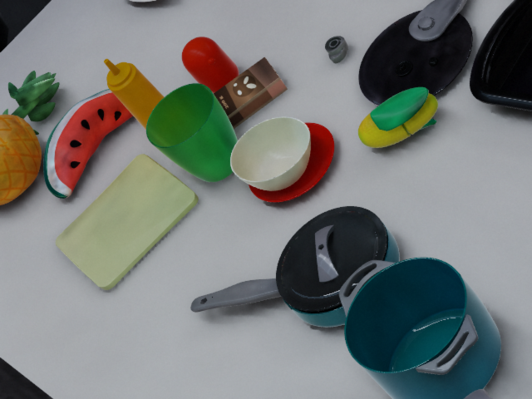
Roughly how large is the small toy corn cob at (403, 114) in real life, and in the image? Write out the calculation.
Real size ≈ 8.1 cm
Endpoints: (359, 137), (436, 98)
Apparent size = √((436 - 359)² + (137 - 98)²) = 86 px
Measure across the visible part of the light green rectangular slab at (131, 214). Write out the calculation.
Real size ≈ 13.4 cm
Endpoints: (78, 268), (172, 174)
Apparent size = √((172 - 78)² + (268 - 174)²) = 133 px
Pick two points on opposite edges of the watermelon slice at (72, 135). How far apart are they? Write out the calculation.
Real size ≈ 4.9 cm
Endpoints: (57, 123), (93, 152)
Apparent size = √((93 - 57)² + (152 - 123)²) = 46 px
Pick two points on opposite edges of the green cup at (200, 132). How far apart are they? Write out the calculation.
Real size ≈ 7.1 cm
Endpoints: (172, 161), (223, 109)
Apparent size = √((223 - 172)² + (161 - 109)²) = 73 px
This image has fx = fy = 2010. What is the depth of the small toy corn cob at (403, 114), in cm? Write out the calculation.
Depth = focal length · real size / apparent size = 2010 · 8.1 / 86 = 189.3 cm
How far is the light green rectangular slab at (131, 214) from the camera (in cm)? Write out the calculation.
Depth = focal length · real size / apparent size = 2010 · 13.4 / 133 = 202.5 cm
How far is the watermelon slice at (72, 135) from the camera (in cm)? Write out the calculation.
Depth = focal length · real size / apparent size = 2010 · 4.9 / 46 = 214.1 cm
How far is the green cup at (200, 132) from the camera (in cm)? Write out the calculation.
Depth = focal length · real size / apparent size = 2010 · 7.1 / 73 = 195.5 cm
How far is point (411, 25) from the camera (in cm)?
195.7
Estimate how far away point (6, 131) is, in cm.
211.5
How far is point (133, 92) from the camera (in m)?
2.024
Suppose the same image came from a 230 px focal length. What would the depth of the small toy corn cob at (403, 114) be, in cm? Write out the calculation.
Depth = focal length · real size / apparent size = 230 · 8.1 / 86 = 21.7 cm
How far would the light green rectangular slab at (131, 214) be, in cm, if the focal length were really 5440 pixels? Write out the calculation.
Depth = focal length · real size / apparent size = 5440 · 13.4 / 133 = 548.1 cm
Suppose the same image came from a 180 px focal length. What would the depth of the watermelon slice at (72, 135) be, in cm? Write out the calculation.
Depth = focal length · real size / apparent size = 180 · 4.9 / 46 = 19.2 cm
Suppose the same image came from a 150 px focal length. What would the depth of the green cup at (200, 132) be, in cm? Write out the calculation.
Depth = focal length · real size / apparent size = 150 · 7.1 / 73 = 14.6 cm
